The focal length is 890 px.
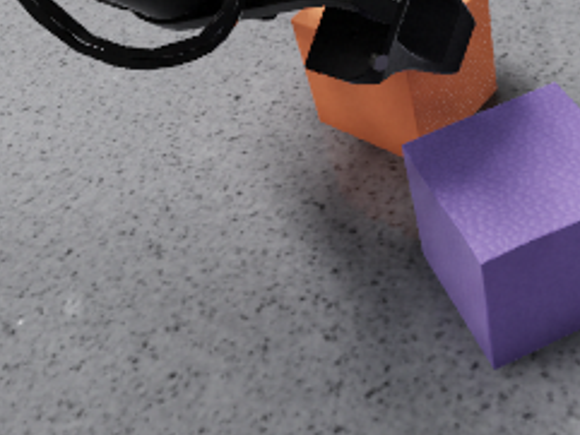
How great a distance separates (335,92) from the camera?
1.275 ft

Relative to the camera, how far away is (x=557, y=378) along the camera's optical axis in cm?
29.9

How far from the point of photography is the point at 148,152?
1.408 ft

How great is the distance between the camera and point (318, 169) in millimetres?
395

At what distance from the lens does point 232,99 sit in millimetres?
441

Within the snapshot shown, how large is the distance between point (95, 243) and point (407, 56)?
188mm

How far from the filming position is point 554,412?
292 millimetres

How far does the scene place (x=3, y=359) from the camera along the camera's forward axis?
0.366 m

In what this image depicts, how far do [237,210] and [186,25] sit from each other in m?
0.139

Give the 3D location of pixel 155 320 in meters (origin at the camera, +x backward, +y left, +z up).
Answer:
(-0.360, 0.052, -0.040)

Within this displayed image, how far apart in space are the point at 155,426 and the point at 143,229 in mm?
98

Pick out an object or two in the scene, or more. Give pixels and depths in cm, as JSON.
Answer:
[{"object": "purple block", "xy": [487, 195], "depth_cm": 27.9}]

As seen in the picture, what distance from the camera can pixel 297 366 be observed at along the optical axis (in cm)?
33.0

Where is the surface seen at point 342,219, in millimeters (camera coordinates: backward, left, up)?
(-371, -23, -1)
